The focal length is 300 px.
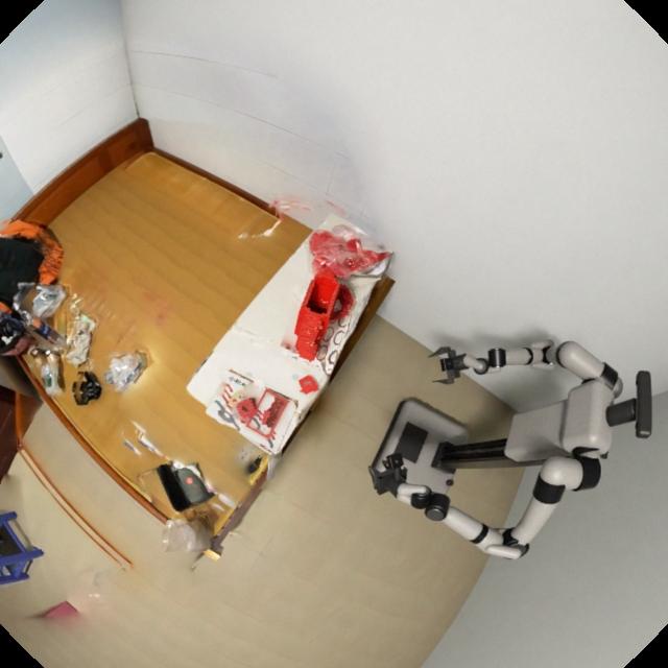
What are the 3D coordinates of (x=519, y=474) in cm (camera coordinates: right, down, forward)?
(138.9, 105.3, 182.3)

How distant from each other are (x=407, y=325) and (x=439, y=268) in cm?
60.2

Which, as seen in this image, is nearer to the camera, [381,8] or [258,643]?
[381,8]

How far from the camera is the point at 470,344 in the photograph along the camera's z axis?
5.788 feet

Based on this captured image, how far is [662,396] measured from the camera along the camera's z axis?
38.33 inches

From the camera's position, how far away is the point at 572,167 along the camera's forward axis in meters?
0.691

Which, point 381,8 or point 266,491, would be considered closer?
point 381,8

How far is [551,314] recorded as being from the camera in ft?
3.987

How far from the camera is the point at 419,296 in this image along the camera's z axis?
1695mm

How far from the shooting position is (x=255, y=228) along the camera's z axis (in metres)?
1.644

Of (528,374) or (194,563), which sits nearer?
(194,563)

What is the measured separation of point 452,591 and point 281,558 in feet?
3.870

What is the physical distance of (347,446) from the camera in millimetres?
1691

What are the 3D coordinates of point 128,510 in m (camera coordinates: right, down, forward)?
(-1.172, 1.011, 1.256)

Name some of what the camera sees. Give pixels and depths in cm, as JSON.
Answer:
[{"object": "dark grey case", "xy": [198, 494], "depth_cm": 105.2}, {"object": "white printed sheet", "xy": [239, 384], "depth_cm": 99.7}, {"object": "crumpled bag", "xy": [180, 535], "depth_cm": 87.4}]

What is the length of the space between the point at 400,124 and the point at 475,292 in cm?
88.6

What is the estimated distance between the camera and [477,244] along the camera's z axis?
3.929 feet

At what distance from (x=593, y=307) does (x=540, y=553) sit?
1454mm
